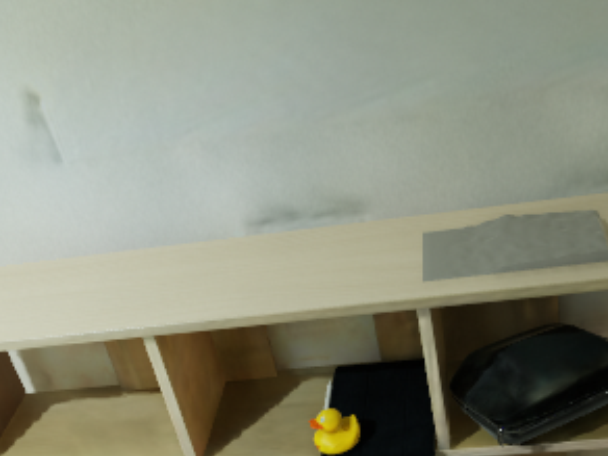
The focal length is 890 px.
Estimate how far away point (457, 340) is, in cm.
148.9
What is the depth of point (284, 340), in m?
1.600
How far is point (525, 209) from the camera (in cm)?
134.0
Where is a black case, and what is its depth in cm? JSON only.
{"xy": [498, 390], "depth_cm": 127.6}
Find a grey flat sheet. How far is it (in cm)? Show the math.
Position in the image: (527, 234)
Endpoints: (422, 253), (605, 232)
Size in the image = sqrt((605 - 422)^2 + (253 - 232)^2) = 184 px
Real size: about 25.2 cm
Depth = focal length * real size / size in the image = 890 * 25.2 / 184 = 121.9 cm
